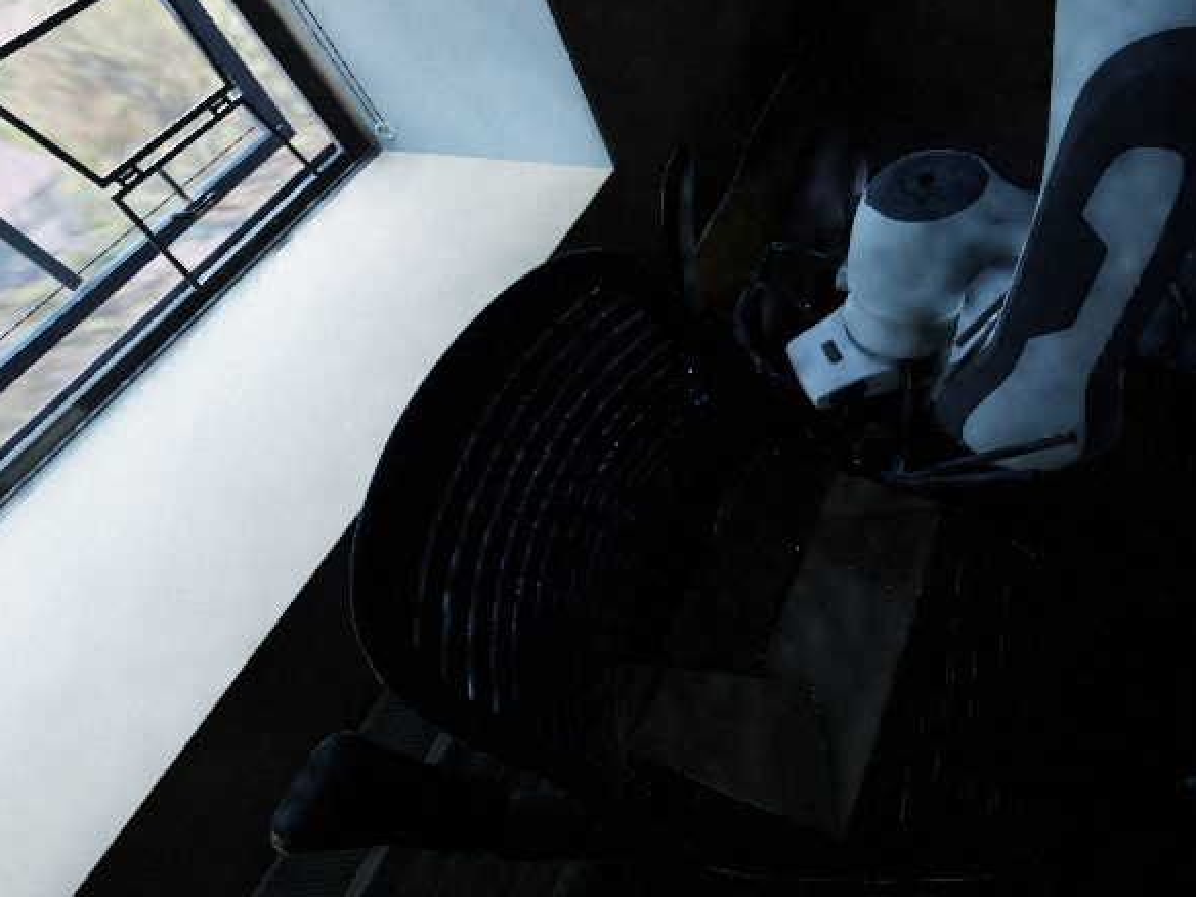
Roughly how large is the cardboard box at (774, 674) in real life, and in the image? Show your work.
Actual size ≈ 33.4 cm
Opposite edges: (733, 800), (843, 471)
Apparent size = √((843 − 733)² + (800 − 471)²) = 347 px
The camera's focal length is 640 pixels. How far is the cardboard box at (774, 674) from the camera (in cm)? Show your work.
Distance from the camera = focal length × actual size / apparent size = 640 × 33.4 / 347 = 61.6 cm
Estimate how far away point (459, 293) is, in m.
0.78
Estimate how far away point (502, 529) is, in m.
0.56
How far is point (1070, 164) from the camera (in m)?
0.26
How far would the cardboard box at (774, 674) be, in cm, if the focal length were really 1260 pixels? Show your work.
Distance from the camera = focal length × actual size / apparent size = 1260 × 33.4 / 347 = 121.3 cm
